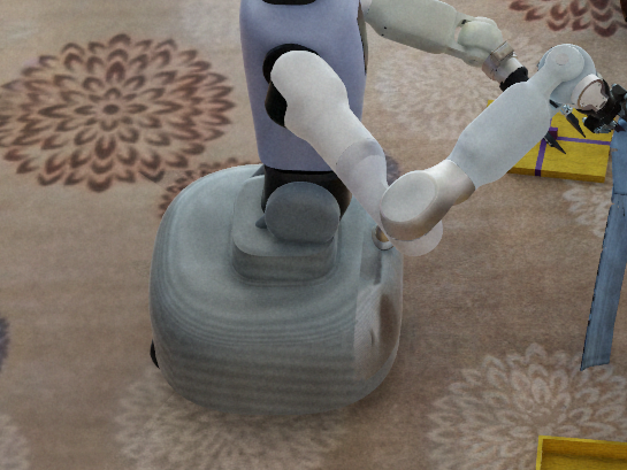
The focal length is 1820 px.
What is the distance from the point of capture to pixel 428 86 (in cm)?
438.0

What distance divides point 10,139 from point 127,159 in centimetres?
29.7

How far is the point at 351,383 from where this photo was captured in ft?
11.517

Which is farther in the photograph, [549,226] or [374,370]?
[549,226]

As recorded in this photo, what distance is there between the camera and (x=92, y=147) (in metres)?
4.274

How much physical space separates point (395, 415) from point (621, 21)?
4.689 ft

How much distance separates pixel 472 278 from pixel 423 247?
0.945 metres

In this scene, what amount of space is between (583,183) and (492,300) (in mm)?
432

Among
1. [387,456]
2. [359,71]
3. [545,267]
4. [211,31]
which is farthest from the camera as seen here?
[211,31]

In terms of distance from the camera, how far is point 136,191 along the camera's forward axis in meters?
4.148

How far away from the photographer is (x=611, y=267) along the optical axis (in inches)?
137.51

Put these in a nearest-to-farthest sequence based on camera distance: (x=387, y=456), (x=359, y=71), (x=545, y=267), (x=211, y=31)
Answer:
1. (x=359, y=71)
2. (x=387, y=456)
3. (x=545, y=267)
4. (x=211, y=31)

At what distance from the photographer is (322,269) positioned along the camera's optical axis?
3.512 metres

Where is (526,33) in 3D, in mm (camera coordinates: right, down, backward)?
(527, -499, -4519)

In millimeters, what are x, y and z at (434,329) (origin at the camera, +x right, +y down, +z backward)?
(250, 195, -3769)

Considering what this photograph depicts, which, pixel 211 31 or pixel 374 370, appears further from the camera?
pixel 211 31

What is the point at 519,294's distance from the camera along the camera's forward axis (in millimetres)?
3831

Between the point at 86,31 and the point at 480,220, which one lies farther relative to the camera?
the point at 86,31

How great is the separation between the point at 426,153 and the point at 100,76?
2.809ft

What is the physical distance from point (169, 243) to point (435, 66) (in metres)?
1.097

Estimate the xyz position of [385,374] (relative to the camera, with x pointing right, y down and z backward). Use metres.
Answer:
(0.143, 0.275, -3.601)

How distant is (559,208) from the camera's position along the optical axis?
13.213ft

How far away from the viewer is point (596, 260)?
3.897m
